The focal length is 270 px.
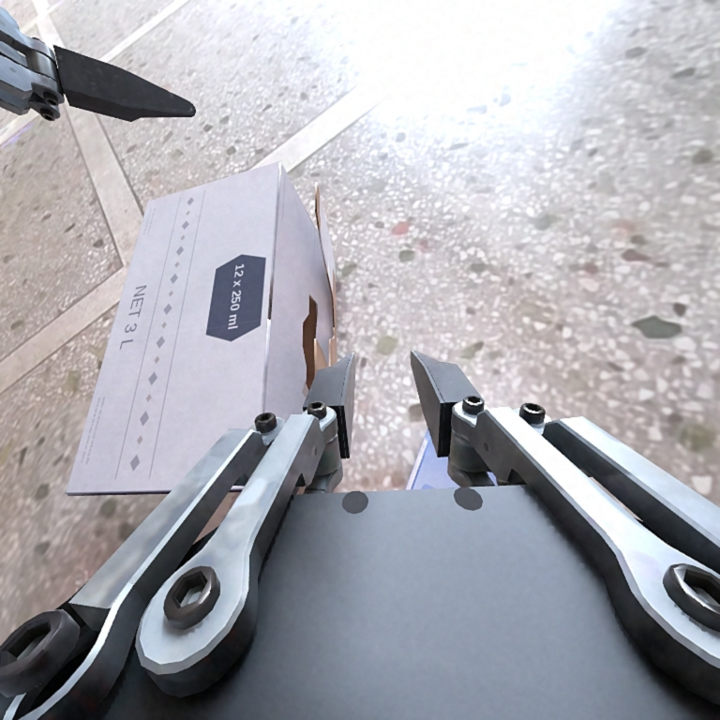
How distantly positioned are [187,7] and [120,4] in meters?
0.497

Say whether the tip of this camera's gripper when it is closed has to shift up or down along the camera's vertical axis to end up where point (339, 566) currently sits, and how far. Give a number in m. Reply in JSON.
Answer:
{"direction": "down", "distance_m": 0.030}

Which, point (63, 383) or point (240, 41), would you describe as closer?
point (63, 383)

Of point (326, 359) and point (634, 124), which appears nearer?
point (326, 359)

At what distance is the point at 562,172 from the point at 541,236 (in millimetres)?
106

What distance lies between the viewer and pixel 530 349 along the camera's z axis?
0.971ft

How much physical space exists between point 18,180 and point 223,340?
3.772 ft

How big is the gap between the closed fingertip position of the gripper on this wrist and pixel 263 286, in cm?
12.3

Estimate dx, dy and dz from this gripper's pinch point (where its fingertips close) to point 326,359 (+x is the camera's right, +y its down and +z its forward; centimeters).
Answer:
(-5.0, 0.1, 16.9)

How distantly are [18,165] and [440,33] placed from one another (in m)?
1.202

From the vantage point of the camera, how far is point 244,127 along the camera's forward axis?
0.569 metres

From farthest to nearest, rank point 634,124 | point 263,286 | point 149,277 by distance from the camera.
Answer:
point 634,124
point 149,277
point 263,286

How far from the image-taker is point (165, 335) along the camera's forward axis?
0.706ft

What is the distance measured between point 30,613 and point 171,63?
1.243 metres

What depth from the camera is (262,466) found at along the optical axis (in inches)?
1.86

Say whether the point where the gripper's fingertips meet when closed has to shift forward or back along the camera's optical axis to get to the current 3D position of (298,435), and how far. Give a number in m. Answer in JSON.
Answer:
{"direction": "back", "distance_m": 0.082}

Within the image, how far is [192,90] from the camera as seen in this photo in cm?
67.8

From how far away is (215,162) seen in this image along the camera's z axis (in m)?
0.555

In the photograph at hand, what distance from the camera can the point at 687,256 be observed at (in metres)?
0.287

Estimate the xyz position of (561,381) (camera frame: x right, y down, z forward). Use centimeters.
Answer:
(20.9, 2.2, 27.9)

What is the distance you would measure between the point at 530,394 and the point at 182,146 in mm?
841

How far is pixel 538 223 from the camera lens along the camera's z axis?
0.340 metres

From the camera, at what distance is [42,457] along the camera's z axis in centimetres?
41.8

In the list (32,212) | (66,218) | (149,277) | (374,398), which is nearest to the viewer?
(149,277)

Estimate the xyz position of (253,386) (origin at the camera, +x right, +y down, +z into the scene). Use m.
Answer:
(-0.072, 0.018, 0.181)

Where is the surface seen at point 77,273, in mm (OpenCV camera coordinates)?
(-579, -178, 550)

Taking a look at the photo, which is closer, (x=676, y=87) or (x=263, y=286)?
(x=263, y=286)
